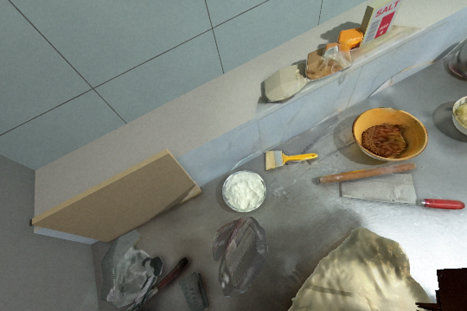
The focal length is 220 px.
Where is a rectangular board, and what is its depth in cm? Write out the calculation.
Position in the image: (98, 209)
Endpoints: (66, 232), (185, 170)
Size in pixels = √((185 − 66)² + (232 − 170)²) = 134 px
True size ≈ 41.5 cm
Distance = focal length × true size ÷ size in pixels = 220 × 41.5 ÷ 134 = 68.1 cm
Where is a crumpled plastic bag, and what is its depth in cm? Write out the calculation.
Position in the image: (124, 278)
Endpoints: (110, 244), (136, 301)
Size in pixels = √((136 − 110)² + (301 − 244)²) = 63 px
True size ≈ 21.6 cm
Distance = focal length × true size ÷ size in pixels = 220 × 21.6 ÷ 63 = 75.4 cm
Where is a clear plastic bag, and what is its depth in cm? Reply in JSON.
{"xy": [242, 244], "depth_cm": 66.4}
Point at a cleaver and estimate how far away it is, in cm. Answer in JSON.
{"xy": [399, 193], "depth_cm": 72.3}
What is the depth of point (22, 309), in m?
0.55
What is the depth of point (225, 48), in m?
0.75
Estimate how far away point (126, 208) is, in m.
0.74
